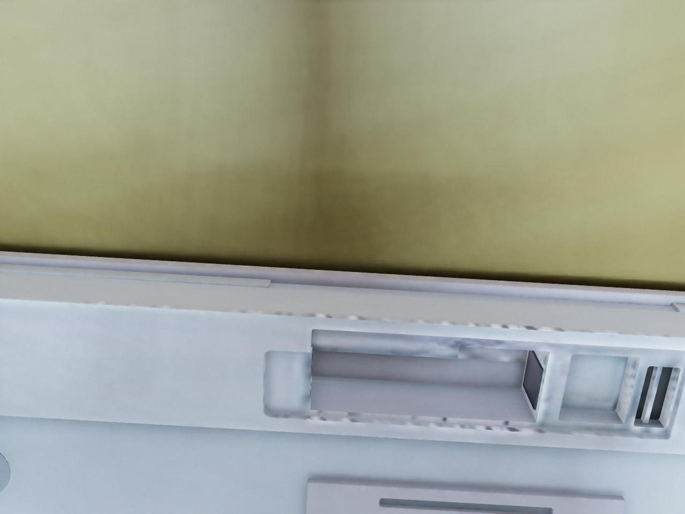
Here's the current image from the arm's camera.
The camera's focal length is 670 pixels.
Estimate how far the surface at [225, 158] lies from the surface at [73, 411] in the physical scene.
50 millimetres
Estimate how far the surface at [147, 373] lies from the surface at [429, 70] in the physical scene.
69 millimetres
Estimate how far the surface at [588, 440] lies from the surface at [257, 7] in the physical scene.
91 millimetres
